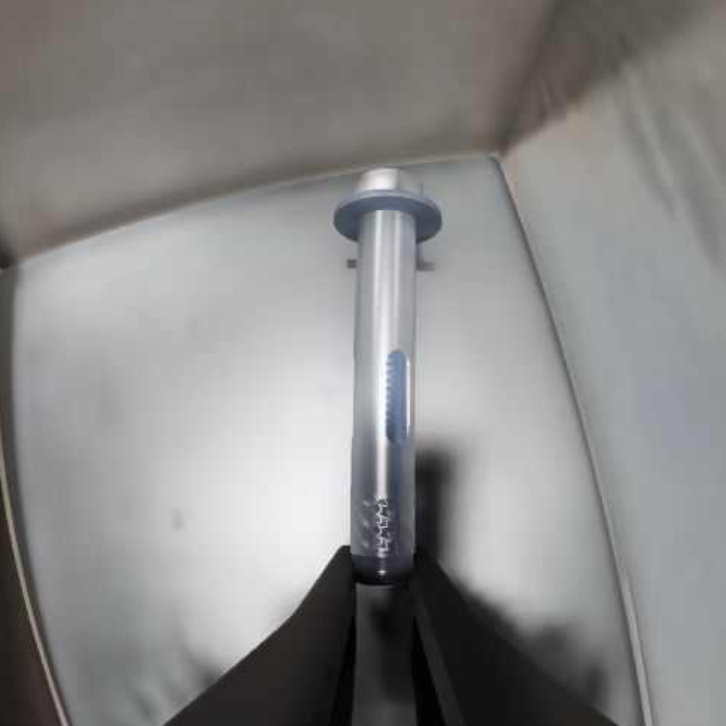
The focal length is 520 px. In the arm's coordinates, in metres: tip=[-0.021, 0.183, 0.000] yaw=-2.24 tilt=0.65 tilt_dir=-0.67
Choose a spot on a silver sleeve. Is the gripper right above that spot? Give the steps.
Silver sleeve: pixel (389, 257)
Spot straight below the gripper: (382, 560)
Error right in the image ≈ 0.000 m
Error up in the image ≈ 0.063 m
Image right, in the arm's axes = (cos(yaw), sin(yaw)) = (cos(-2.24), sin(-2.24)) = (-0.620, -0.784)
Image up, in the arm's axes = (-sin(yaw), cos(yaw)) = (0.784, -0.620)
Move = error right × image right + error up × image up = 0.000 × (-0.620, -0.784) + 0.063 × (0.784, -0.620) = (0.049, -0.039) m
New position = tip + move = (-0.021, 0.183) + (0.049, -0.039) = (0.028, 0.144) m
Length of the move = √(0.049² + (-0.039)²) = 0.063 m
Lined up (within 0.02 m)? 0.063 ≥ 0.02, so no
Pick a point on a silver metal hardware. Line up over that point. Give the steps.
Silver metal hardware: pixel (424, 212)
Spot straight below the gripper: (382, 560)
Error right in the image ≈ 0.007 m
Error up in the image ≈ 0.073 m
Image right, in the arm's axes = (cos(yaw), sin(yaw)) = (cos(-2.24), sin(-2.24)) = (-0.620, -0.784)
Image up, in the arm's axes = (-sin(yaw), cos(yaw)) = (0.784, -0.620)
Move = error right × image right + error up × image up = 0.007 × (-0.620, -0.784) + 0.073 × (0.784, -0.620) = (0.053, -0.051) m
New position = tip + move = (-0.021, 0.183) + (0.053, -0.051) = (0.032, 0.132) m
Length of the move = √(0.053² + (-0.051)²) = 0.074 m
Lined up to begin with (within 0.02 m)? 0.074 ≥ 0.02, so no
